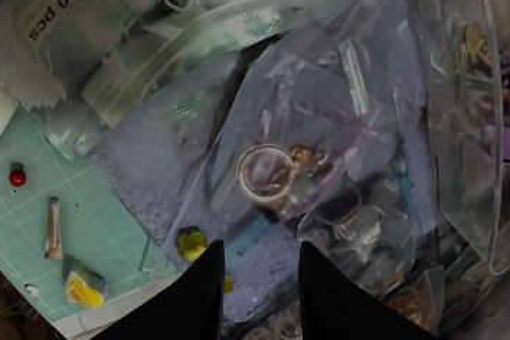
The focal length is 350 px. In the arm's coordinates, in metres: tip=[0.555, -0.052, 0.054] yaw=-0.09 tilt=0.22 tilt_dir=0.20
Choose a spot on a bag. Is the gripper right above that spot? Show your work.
Bag: at (340, 111)
Spot straight below the gripper: (229, 165)
Gap right in the image: about 0.060 m
Gap up in the image: about 0.028 m
Image right, in the arm's axes = (cos(yaw), sin(yaw)) = (cos(-0.09), sin(-0.09)) = (0.996, -0.090)
Image up, in the arm's axes = (-sin(yaw), cos(yaw)) = (0.090, 0.996)
Move = gap right * image right + gap up * image up = 0.060 * (0.996, -0.090) + 0.028 * (0.090, 0.996) = (0.062, 0.022) m
New position = tip + move = (0.555, -0.052) + (0.062, 0.022) = (0.617, -0.030) m
Length of the move = sqrt(0.062^2 + 0.022^2) = 0.066 m
Lined up (within 0.02 m)? 0.066 >= 0.02, so no
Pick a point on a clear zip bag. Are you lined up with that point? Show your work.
Clear zip bag: at (149, 6)
Spot straight below the gripper: (229, 165)
Gap right in the image: about -0.034 m
Gap up in the image: about 0.081 m
Image right, in the arm's axes = (cos(yaw), sin(yaw)) = (cos(-0.09), sin(-0.09)) = (0.996, -0.090)
Image up, in the arm's axes = (-sin(yaw), cos(yaw)) = (0.090, 0.996)
Move = gap right * image right + gap up * image up = -0.034 * (0.996, -0.090) + 0.081 * (0.090, 0.996) = (-0.027, 0.084) m
New position = tip + move = (0.555, -0.052) + (-0.027, 0.084) = (0.528, 0.032) m
Length of the move = sqrt((-0.027)^2 + 0.084^2) = 0.088 m
Lined up (within 0.02 m)? 0.088 >= 0.02, so no
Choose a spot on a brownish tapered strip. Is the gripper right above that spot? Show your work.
Brownish tapered strip: at (55, 251)
Spot straight below the gripper: (229, 165)
Gap right in the image: about -0.111 m
Gap up in the image: about -0.050 m
Image right, in the arm's axes = (cos(yaw), sin(yaw)) = (cos(-0.09), sin(-0.09)) = (0.996, -0.090)
Image up, in the arm's axes = (-sin(yaw), cos(yaw)) = (0.090, 0.996)
Move = gap right * image right + gap up * image up = -0.111 * (0.996, -0.090) + (-0.050) * (0.090, 0.996) = (-0.115, -0.040) m
New position = tip + move = (0.555, -0.052) + (-0.115, -0.040) = (0.440, -0.092) m
Length of the move = sqrt((-0.115)^2 + (-0.040)^2) = 0.122 m
Lined up (within 0.02 m)? 0.122 >= 0.02, so no
